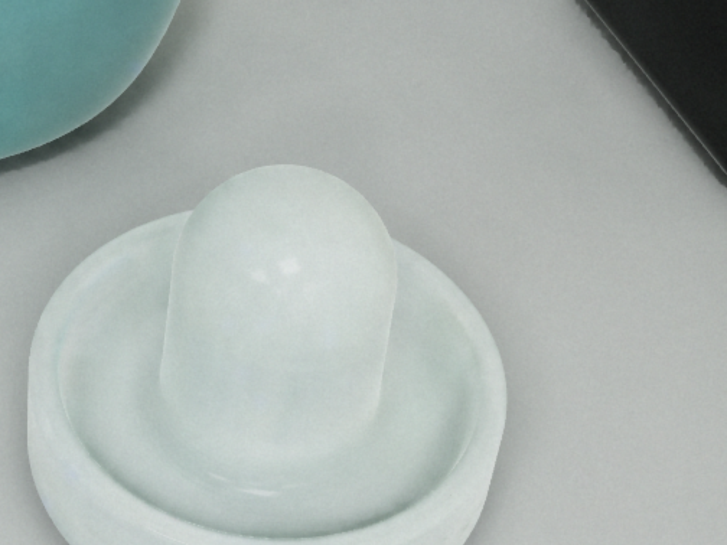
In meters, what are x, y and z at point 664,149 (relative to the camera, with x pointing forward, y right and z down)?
(0.342, 0.096, -0.039)

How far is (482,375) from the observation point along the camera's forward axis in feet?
0.74

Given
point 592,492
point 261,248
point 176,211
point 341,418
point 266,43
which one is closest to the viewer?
point 261,248

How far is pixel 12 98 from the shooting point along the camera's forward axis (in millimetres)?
249

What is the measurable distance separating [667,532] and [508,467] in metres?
0.04

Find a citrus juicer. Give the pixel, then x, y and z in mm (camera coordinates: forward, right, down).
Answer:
(181, 415), at (210, -36, 28)

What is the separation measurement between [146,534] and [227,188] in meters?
0.06

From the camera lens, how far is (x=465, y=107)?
34.3cm

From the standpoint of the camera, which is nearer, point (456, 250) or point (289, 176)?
point (289, 176)

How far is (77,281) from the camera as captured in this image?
0.23m

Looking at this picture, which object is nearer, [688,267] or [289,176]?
[289,176]

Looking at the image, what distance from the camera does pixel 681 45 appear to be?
1.119ft

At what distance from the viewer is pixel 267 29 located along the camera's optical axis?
36.1 centimetres

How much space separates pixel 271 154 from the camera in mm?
309

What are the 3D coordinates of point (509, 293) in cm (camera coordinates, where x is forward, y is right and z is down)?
(28.0, 3.8, 0.5)

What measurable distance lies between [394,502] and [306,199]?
66 millimetres

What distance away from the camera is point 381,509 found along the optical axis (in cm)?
21.2

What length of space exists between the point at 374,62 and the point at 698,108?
10.4 cm
